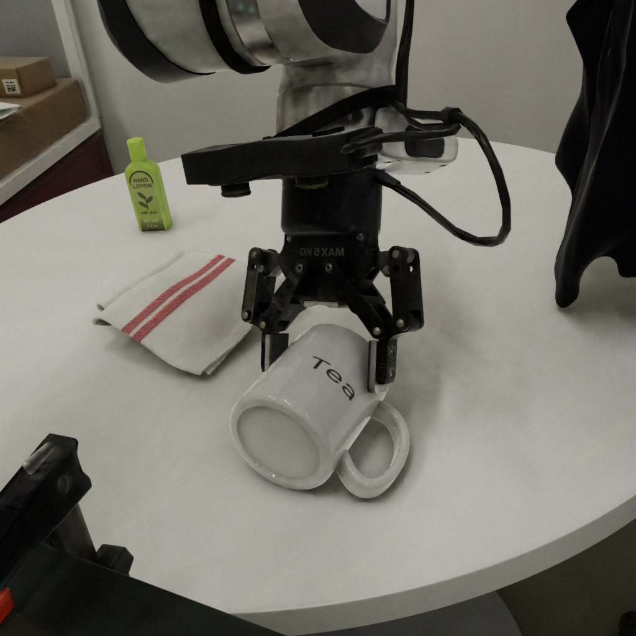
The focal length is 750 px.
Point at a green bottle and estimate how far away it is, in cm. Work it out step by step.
Position in the image: (143, 195)
Edge pixels: (139, 160), (157, 230)
Size in the image = √((157 - 139)² + (230 - 160)²) = 72 px
Physical size ≈ 9.2 cm
Distance from the camera = focal length · physical size / size in the image = 750 · 9.2 / 72 = 95.8 cm
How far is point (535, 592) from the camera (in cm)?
130.3
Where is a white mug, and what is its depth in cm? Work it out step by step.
Position in the image: (297, 397)
Edge pixels: (269, 366), (393, 482)
Size in the image = √((393 - 269)² + (482 - 366)²) = 170 px
Physical size ≈ 11.6 cm
Distance from the camera = focal length · physical size / size in the image = 750 · 11.6 / 170 = 51.2 cm
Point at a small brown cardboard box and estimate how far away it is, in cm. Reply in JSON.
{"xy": [30, 75], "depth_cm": 132.2}
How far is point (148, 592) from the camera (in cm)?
31.3
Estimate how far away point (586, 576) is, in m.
1.32
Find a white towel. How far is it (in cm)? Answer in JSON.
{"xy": [206, 314], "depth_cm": 70.1}
